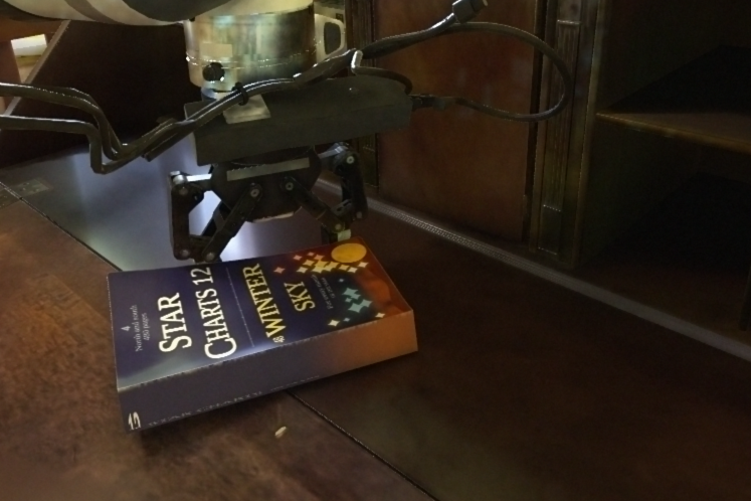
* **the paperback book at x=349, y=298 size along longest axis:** 192mm.
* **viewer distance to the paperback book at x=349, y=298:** 476mm.
